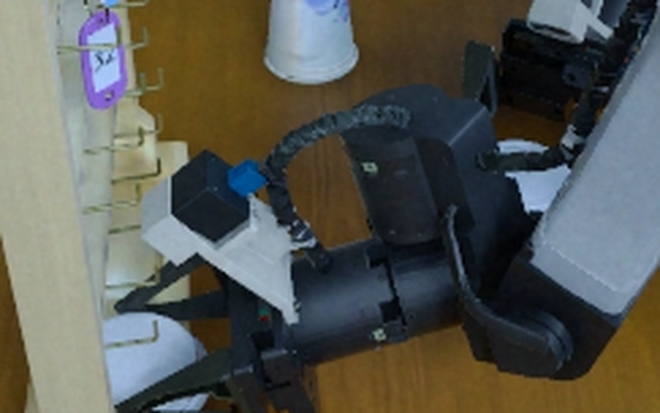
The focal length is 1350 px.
From the camera, how far is the spot at column 479, row 6? 1045 millimeters.
In terms of depth, which comes first from the camera: the white cup at column 324, row 50 or the purple tag at column 112, row 69? The purple tag.
I'd like the distance from the camera to the spot at column 4, row 221. 539 millimeters.
From where the camera sits, does the spot at column 585, row 232 lie nearer than the spot at column 4, row 63? Yes or no? No.
Depth-wise, which is further back, the spot at column 207, row 324 or the spot at column 384, row 226? The spot at column 207, row 324.
What's the camera depth reading for the spot at column 392, row 210? 658 millimeters.
